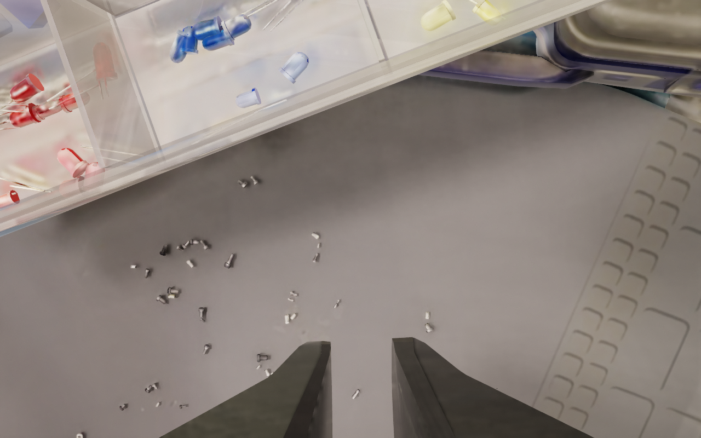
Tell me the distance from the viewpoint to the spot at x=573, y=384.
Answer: ~0.256 metres
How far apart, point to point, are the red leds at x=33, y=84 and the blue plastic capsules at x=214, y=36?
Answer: ~0.051 metres
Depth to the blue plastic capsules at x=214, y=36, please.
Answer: ~0.182 metres
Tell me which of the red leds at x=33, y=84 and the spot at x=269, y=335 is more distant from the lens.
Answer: The spot at x=269, y=335
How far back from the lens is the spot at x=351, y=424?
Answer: ~0.269 metres
